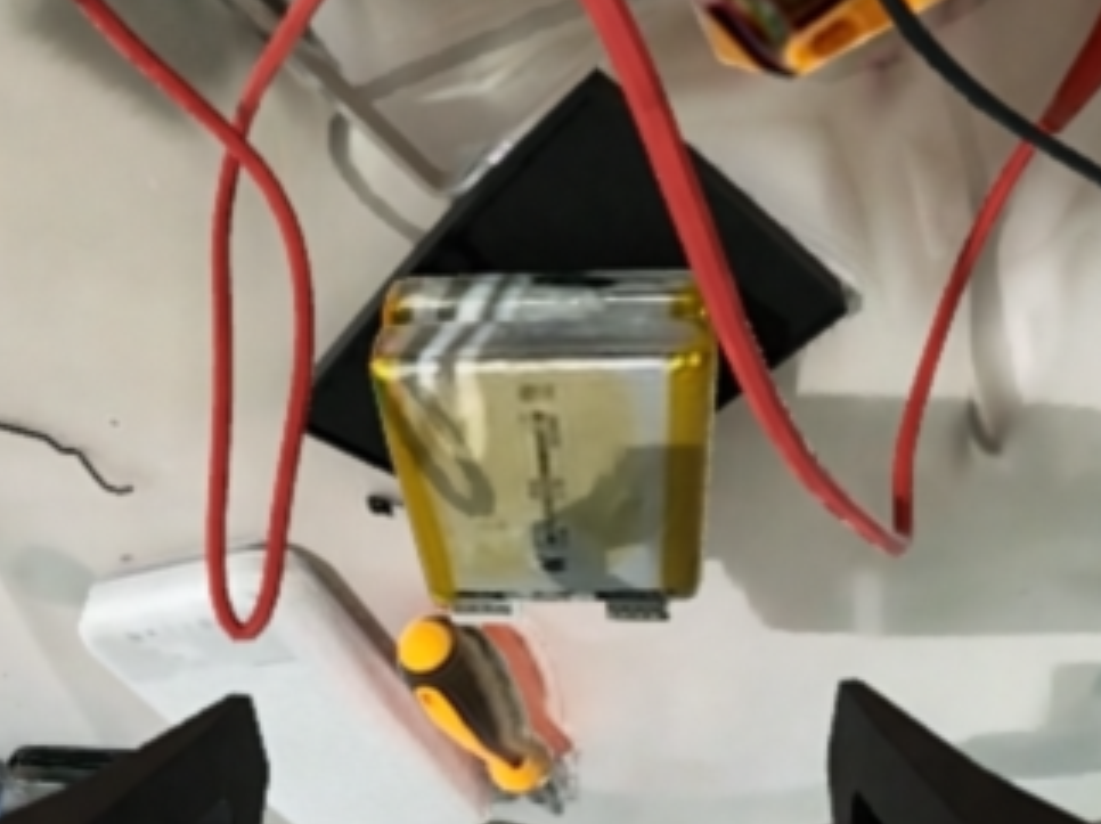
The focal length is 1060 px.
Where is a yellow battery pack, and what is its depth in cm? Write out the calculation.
Position in the image: (538, 405)
Edges: (390, 446), (711, 446)
Size in the image = 711 - 390 = 321 px
Real size ~ 5.2 cm
Distance = focal length * real size / size in the image = 1060 * 5.2 / 321 = 17.2 cm
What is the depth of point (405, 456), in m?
0.170
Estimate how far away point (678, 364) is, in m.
0.156
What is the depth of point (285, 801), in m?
0.308
